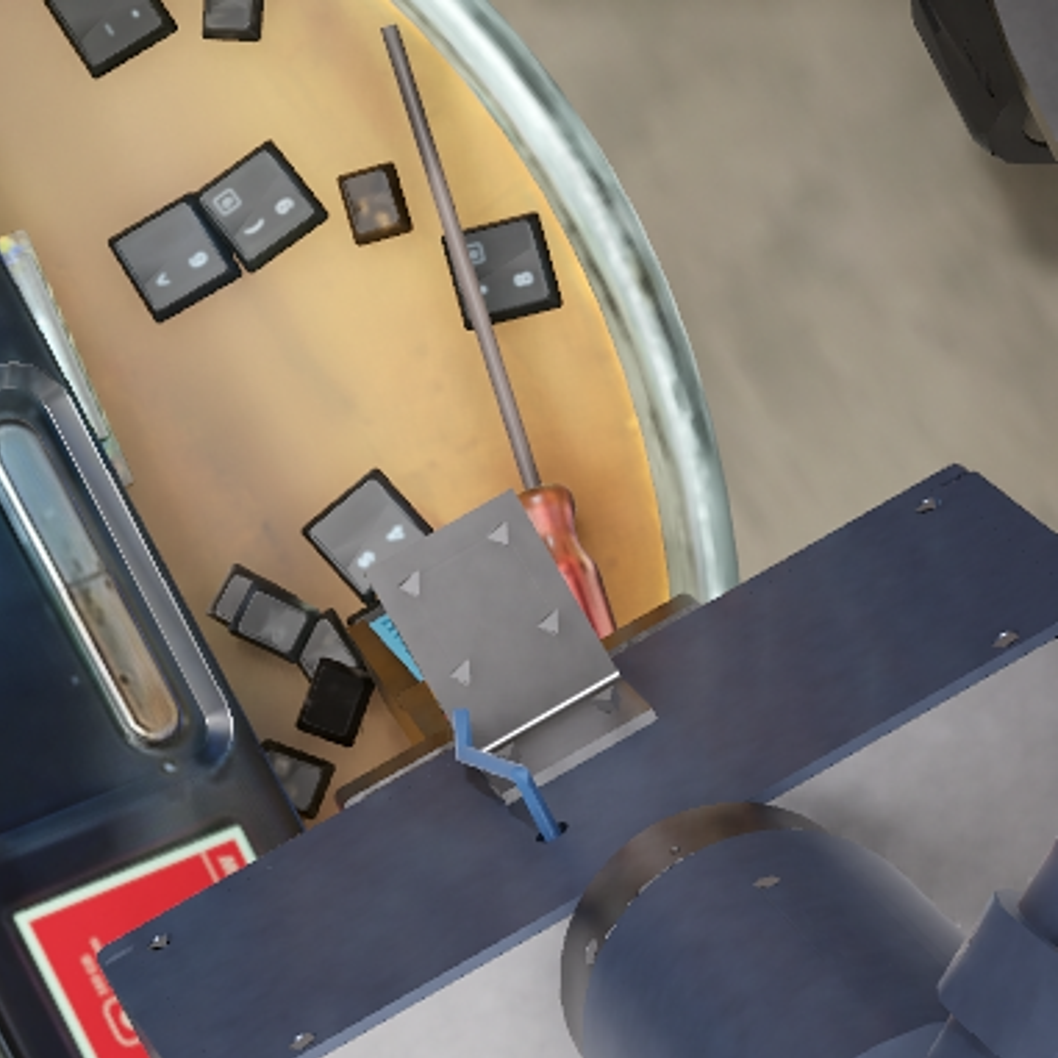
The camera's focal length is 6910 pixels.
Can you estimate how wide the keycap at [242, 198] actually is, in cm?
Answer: 2 cm
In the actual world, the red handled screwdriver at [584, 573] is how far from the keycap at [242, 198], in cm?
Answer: 9 cm
